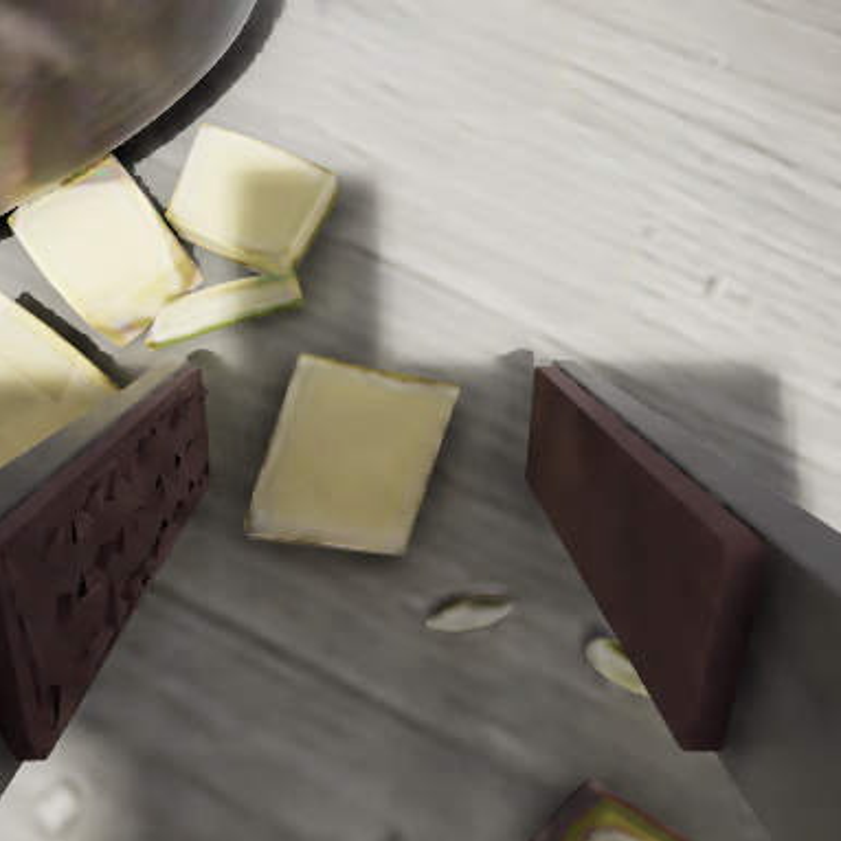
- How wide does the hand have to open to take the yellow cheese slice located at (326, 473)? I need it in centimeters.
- 2.7 cm
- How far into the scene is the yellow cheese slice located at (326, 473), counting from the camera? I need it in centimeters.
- 10.1 cm
